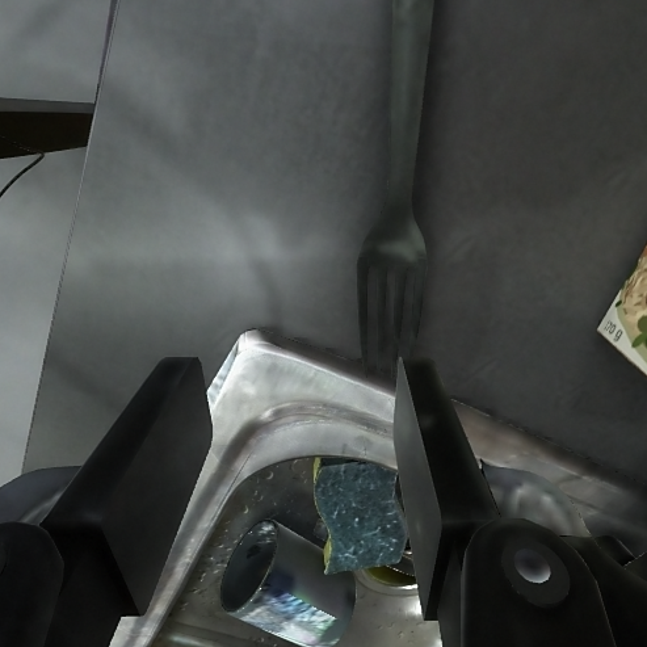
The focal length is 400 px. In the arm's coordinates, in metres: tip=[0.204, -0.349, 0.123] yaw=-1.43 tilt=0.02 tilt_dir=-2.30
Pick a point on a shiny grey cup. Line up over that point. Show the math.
Shiny grey cup: at (281, 578)
Going straight down, the gripper lands at: (313, 281)
Offset right in the image ~ -0.036 m
Offset up in the image ~ -0.277 m
Image right, in the arm's axes = (cos(yaw), sin(yaw)) = (cos(-1.43), sin(-1.43)) = (0.140, -0.990)
Image up, in the arm's axes = (-sin(yaw), cos(yaw)) = (0.990, 0.140)
Move = offset right * image right + offset up * image up = -0.036 * (0.140, -0.990) + (-0.277) * (0.990, 0.140) = (-0.279, -0.003) m
Target = tip + move = (0.204, -0.349) + (-0.279, -0.003) = (-0.075, -0.352) m
Length of the move = sqrt((-0.279)**2 + (-0.003)**2) = 0.279 m
Lined up to begin with (within 0.02 m)? 0.279 >= 0.02, so no
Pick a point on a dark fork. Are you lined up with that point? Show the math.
Dark fork: at (408, 38)
Going straight down, the gripper lands at: (313, 281)
Offset right in the image ~ 0.027 m
Offset up in the image ~ 0.069 m
Image right, in the arm's axes = (cos(yaw), sin(yaw)) = (cos(-1.43), sin(-1.43)) = (0.140, -0.990)
Image up, in the arm's axes = (-sin(yaw), cos(yaw)) = (0.990, 0.140)
Move = offset right * image right + offset up * image up = 0.027 * (0.140, -0.990) + 0.069 * (0.990, 0.140) = (0.072, -0.017) m
Target = tip + move = (0.204, -0.349) + (0.072, -0.017) = (0.276, -0.366) m
Length of the move = sqrt(0.072**2 + (-0.017)**2) = 0.074 m
Lined up (within 0.02 m)? 0.074 >= 0.02, so no
